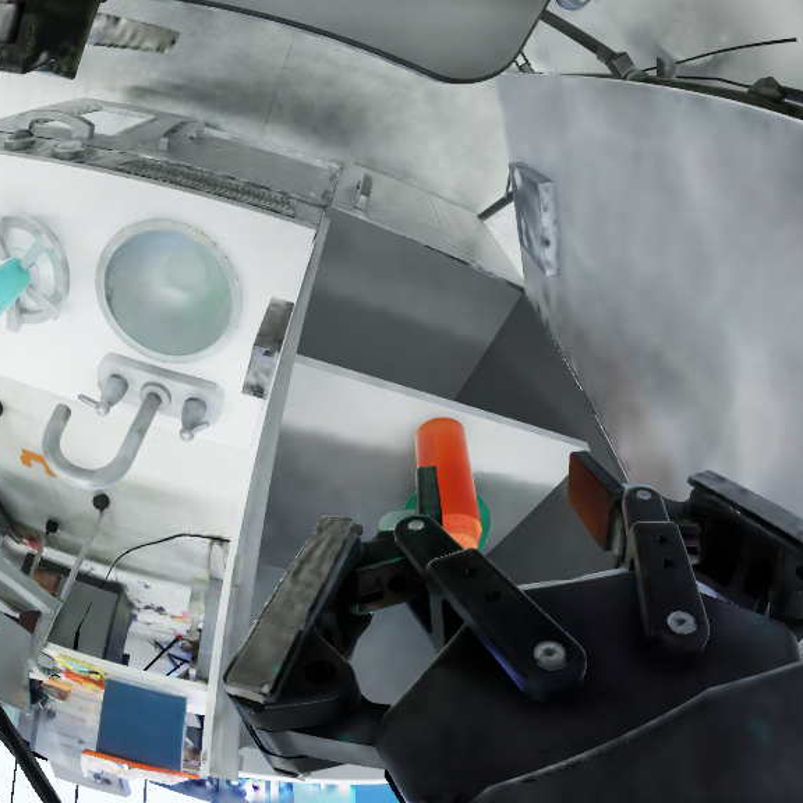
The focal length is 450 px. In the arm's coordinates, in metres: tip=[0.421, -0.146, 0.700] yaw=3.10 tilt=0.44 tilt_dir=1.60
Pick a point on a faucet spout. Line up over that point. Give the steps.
Faucet spout: at (135, 438)
Where the gripper would land: (396, 150)
Gap right in the image ~ -0.305 m
Gap up in the image ~ -0.130 m
Image right, in the arm's axes = (cos(yaw), sin(yaw)) = (cos(3.10), sin(3.10)) = (-0.999, 0.042)
Image up, in the arm's axes = (-sin(yaw), cos(yaw)) = (-0.042, -0.999)
Move = gap right * image right + gap up * image up = -0.305 * (-0.999, 0.042) + (-0.130) * (-0.042, -0.999) = (0.310, 0.117) m
Goal = tip + move = (0.421, -0.146) + (0.310, 0.117) = (0.731, -0.029) m
Distance to move = sqrt(0.310**2 + 0.117**2) = 0.331 m
Lined up before the move (within 0.02 m)? 0.331 >= 0.02, so no
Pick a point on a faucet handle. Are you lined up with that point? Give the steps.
Faucet handle: at (193, 404)
Where the gripper would land: (396, 150)
Gap right in the image ~ -0.263 m
Gap up in the image ~ -0.147 m
Image right, in the arm's axes = (cos(yaw), sin(yaw)) = (cos(3.10), sin(3.10)) = (-0.999, 0.042)
Image up, in the arm's axes = (-sin(yaw), cos(yaw)) = (-0.042, -0.999)
Move = gap right * image right + gap up * image up = -0.263 * (-0.999, 0.042) + (-0.147) * (-0.042, -0.999) = (0.269, 0.136) m
Goal = tip + move = (0.421, -0.146) + (0.269, 0.136) = (0.690, -0.010) m
Distance to move = sqrt(0.269**2 + 0.136**2) = 0.301 m
Lined up (within 0.02 m)? 0.301 >= 0.02, so no
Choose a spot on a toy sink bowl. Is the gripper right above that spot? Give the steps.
Toy sink bowl: at (176, 265)
Where the gripper would land: (396, 150)
Gap right in the image ~ -0.267 m
Gap up in the image ~ -0.019 m
Image right, in the arm's axes = (cos(yaw), sin(yaw)) = (cos(3.10), sin(3.10)) = (-0.999, 0.042)
Image up, in the arm's axes = (-sin(yaw), cos(yaw)) = (-0.042, -0.999)
Move = gap right * image right + gap up * image up = -0.267 * (-0.999, 0.042) + (-0.019) * (-0.042, -0.999) = (0.268, 0.008) m
Goal = tip + move = (0.421, -0.146) + (0.268, 0.008) = (0.689, -0.138) m
Distance to move = sqrt(0.268**2 + 0.008**2) = 0.268 m
Lined up (within 0.02 m)? 0.268 >= 0.02, so no
